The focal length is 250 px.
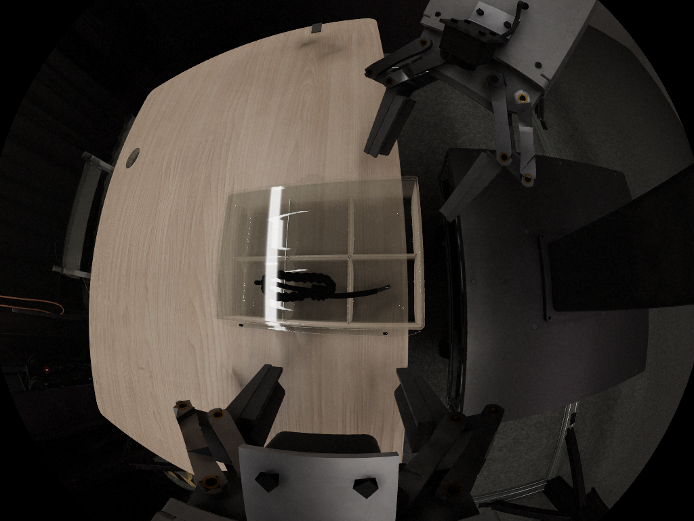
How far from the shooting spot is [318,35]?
0.327m

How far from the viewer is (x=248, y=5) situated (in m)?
0.719

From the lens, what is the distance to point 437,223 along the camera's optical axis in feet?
2.819

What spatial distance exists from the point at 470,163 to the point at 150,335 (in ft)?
2.108

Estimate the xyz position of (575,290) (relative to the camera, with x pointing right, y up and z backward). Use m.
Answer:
(0.383, -0.051, -0.291)

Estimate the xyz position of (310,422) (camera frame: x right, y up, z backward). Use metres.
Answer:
(-0.038, -0.167, -0.217)

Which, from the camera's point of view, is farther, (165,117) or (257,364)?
(165,117)

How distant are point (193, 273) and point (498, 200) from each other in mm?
535

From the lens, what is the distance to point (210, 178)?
29.2 centimetres

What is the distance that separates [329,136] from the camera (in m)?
0.272

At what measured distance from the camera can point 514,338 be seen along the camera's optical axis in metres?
0.375

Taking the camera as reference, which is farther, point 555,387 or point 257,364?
point 555,387

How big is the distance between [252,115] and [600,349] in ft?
2.668

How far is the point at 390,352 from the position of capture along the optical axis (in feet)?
0.719

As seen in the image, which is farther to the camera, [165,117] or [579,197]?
[579,197]

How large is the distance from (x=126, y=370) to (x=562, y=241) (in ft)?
2.568

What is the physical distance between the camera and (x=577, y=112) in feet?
2.719
